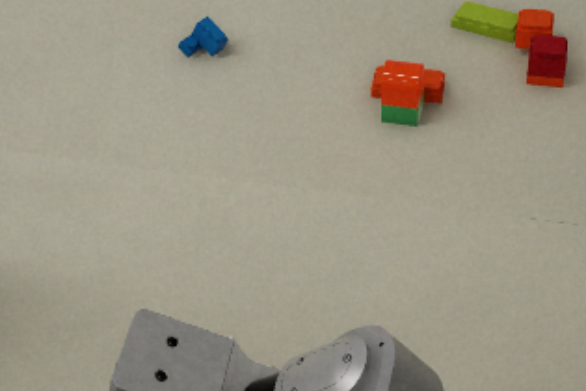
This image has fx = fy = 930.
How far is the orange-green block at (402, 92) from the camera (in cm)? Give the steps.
True size ≈ 5.6 cm
Edges: (402, 61), (402, 124)
Apparent size = 124 - 61 = 63 px
Depth = focal length * true size / apparent size = 930 * 5.6 / 63 = 82.7 cm
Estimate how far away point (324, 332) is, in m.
0.648
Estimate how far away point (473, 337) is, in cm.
63.2
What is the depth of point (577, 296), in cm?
64.9
